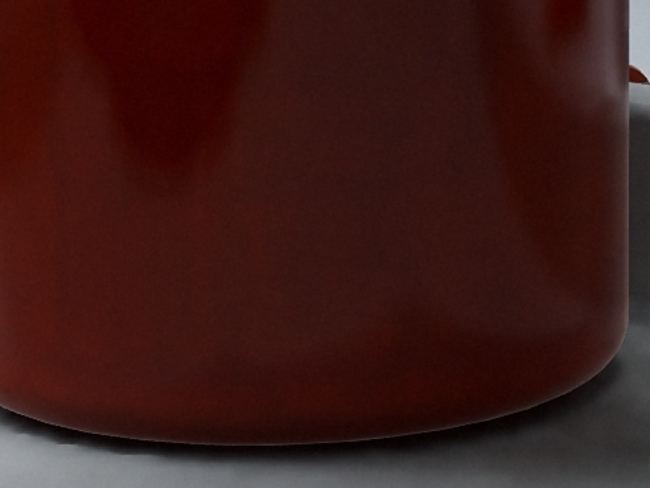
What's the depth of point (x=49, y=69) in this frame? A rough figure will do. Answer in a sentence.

In camera coordinates, point (x=49, y=69) has a depth of 52 cm.

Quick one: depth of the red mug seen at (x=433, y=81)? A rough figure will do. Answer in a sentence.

Along the camera's viewing axis, the red mug seen at (x=433, y=81) is 52 cm out.

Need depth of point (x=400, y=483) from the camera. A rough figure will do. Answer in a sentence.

Point (x=400, y=483) appears at a camera distance of 51 cm.

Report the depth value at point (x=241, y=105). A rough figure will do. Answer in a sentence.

Point (x=241, y=105) is at a depth of 51 cm.

